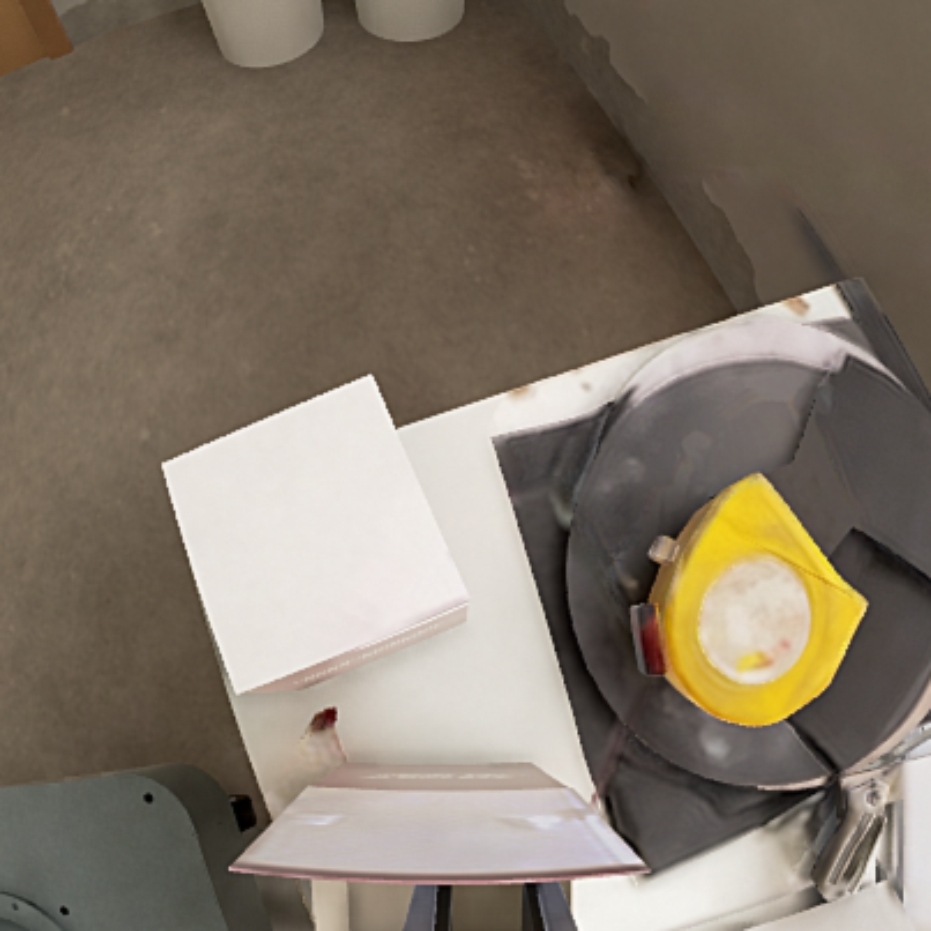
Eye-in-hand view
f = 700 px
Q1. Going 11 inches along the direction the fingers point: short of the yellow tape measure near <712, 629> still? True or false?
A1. False.

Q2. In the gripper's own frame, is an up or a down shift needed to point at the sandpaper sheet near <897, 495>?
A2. up

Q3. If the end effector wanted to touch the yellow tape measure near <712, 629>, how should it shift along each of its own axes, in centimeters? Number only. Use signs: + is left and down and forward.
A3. [-9.3, -4.9, 11.9]

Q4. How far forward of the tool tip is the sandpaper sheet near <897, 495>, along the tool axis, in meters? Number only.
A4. 0.164

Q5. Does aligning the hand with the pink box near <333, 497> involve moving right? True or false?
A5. False.

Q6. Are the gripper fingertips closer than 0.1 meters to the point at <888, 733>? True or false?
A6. False.

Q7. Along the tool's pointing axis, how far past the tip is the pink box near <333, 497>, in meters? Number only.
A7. 0.090

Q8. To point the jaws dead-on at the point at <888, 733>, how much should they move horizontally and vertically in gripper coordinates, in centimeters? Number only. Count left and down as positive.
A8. [-20.0, 1.6]

